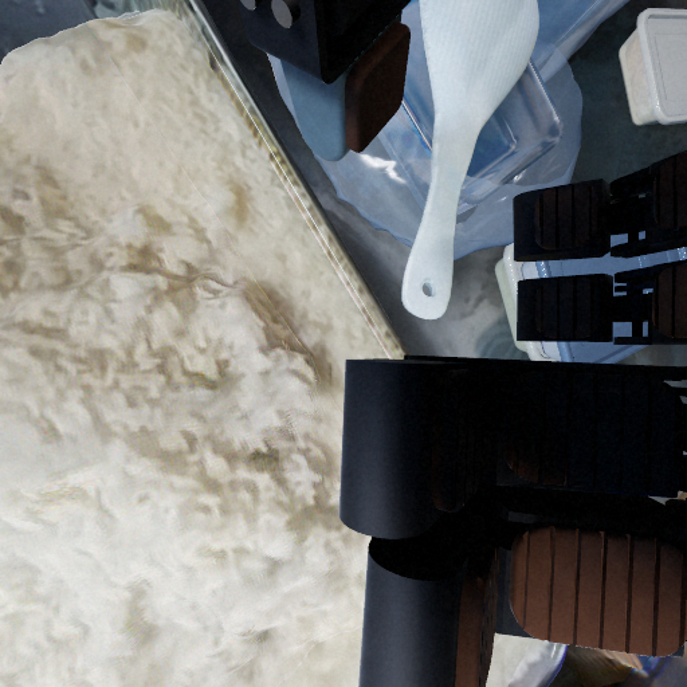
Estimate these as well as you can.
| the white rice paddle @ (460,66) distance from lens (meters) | 0.22 |
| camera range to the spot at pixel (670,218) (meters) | 0.09 |
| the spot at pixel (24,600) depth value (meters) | 0.16 |
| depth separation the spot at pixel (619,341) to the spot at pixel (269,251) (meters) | 0.09 |
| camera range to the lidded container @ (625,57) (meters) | 0.36 |
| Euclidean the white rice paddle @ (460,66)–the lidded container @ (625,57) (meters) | 0.27 |
